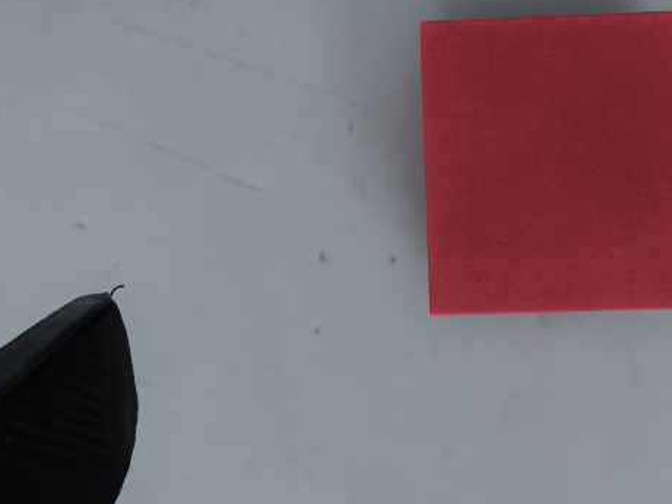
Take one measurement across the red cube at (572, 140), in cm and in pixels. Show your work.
Real span: about 5.0 cm
Edge pixels: (568, 14), (579, 310)
Span in pixels = sqrt((579 - 568)^2 + (310 - 14)^2) = 296 px
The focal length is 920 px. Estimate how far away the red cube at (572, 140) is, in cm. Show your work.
Depth = focal length * real span / span in pixels = 920 * 5.0 / 296 = 15.5 cm
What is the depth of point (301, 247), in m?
0.207
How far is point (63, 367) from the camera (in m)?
0.103
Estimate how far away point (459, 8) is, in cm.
20.6
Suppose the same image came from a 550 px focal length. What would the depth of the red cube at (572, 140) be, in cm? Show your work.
Depth = focal length * real span / span in pixels = 550 * 5.0 / 296 = 9.3 cm
